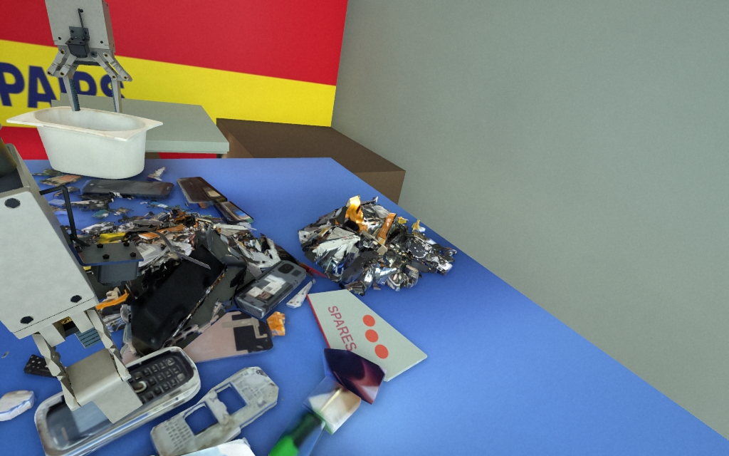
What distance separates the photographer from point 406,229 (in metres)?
0.69

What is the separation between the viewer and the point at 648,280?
76.7cm

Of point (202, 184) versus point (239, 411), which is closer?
point (239, 411)

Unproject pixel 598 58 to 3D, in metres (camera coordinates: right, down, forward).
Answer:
(0.526, -0.382, 0.796)

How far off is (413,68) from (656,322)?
40.73 inches

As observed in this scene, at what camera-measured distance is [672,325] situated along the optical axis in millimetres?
742

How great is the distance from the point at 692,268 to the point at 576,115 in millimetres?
404

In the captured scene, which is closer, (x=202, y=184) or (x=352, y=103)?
(x=202, y=184)

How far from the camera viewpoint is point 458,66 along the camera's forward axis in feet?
3.65

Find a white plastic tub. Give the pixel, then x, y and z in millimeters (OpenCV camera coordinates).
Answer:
(107,140), at (-490, -166, 674)

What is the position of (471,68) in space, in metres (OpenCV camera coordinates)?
(0.325, -0.485, 1.073)

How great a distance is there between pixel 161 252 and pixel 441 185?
953 mm

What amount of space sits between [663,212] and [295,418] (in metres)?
0.82

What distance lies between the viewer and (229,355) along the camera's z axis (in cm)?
39.6

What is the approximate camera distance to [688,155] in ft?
2.26

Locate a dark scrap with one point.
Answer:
[241, 278]

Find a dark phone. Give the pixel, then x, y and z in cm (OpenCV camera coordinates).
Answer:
[174,306], at (-22.0, 9.0, 40.8)

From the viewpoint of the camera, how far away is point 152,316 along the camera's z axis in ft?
1.28

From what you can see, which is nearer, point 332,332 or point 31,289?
point 31,289

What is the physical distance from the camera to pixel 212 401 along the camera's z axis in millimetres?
341
